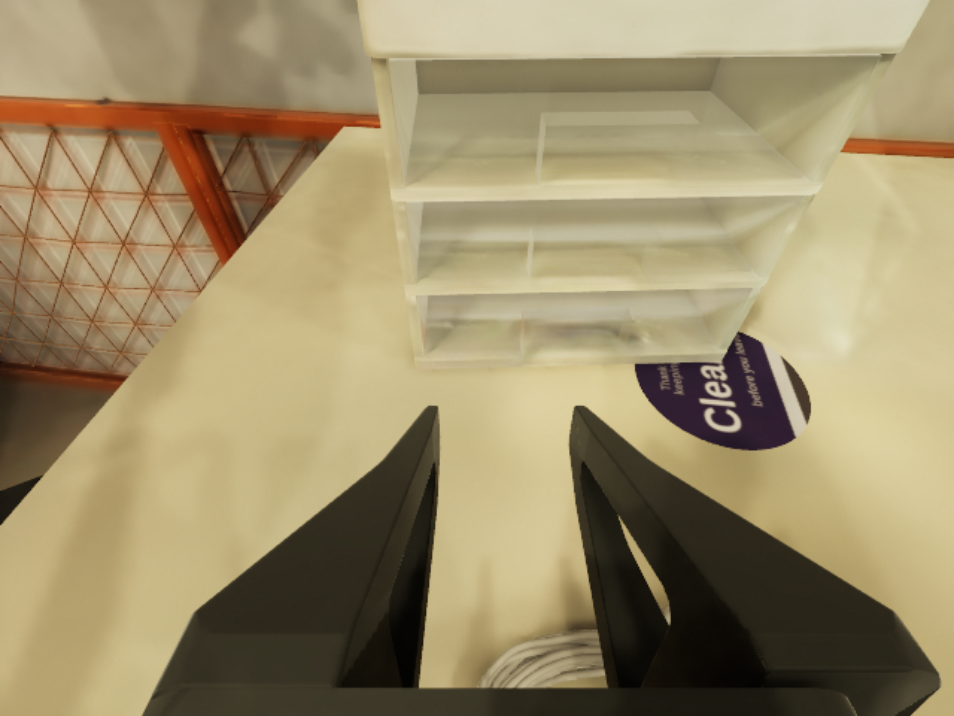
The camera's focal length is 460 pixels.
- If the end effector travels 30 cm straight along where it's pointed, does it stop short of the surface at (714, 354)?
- Nope
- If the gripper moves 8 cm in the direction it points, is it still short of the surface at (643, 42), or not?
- Yep
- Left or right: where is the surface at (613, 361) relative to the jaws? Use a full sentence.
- Relative to the end effector, the surface at (613, 361) falls on the right.
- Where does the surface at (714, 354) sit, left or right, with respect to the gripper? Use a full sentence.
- Relative to the gripper, the surface at (714, 354) is on the right.
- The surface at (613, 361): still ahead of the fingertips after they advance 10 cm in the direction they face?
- Yep
